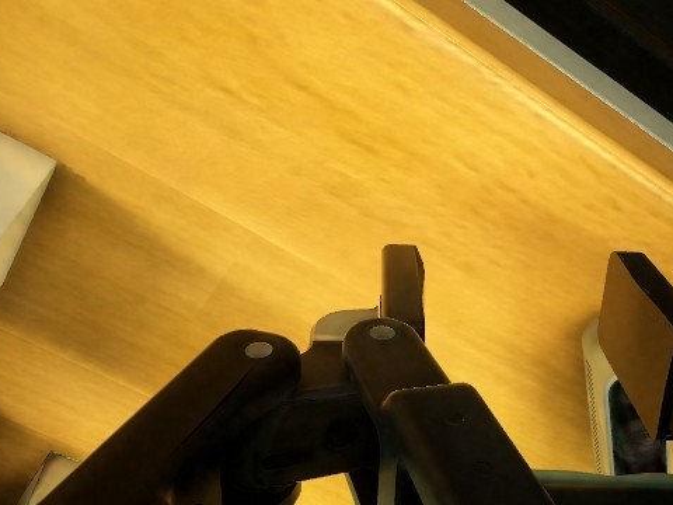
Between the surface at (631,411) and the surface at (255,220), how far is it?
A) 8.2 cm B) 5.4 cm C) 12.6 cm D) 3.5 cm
C) 12.6 cm
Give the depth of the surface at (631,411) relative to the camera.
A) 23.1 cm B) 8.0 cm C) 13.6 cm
A) 23.1 cm
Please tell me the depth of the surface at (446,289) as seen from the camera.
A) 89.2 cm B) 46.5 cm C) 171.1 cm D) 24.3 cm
D) 24.3 cm
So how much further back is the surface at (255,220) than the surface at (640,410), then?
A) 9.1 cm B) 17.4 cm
A) 9.1 cm
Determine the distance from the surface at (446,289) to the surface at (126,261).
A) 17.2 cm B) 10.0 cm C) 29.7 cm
B) 10.0 cm
